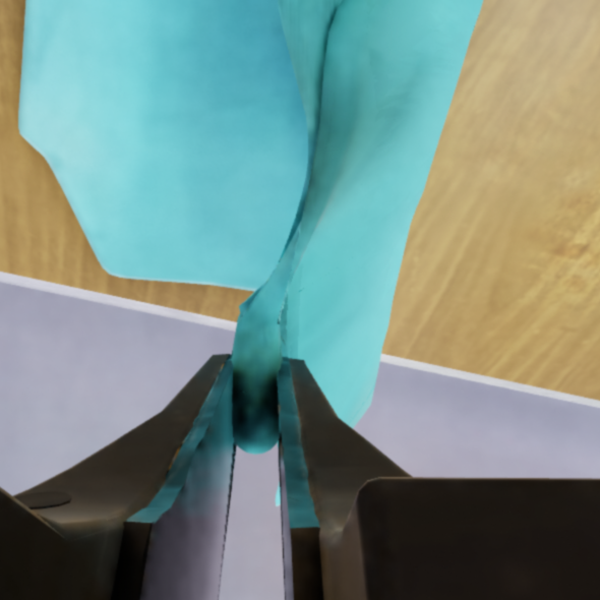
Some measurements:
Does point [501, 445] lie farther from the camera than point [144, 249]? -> Yes
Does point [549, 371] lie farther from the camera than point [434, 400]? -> No
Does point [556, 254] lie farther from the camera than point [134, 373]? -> No
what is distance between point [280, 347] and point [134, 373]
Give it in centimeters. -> Around 21.8 cm
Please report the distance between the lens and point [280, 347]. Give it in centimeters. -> Around 14.0 cm
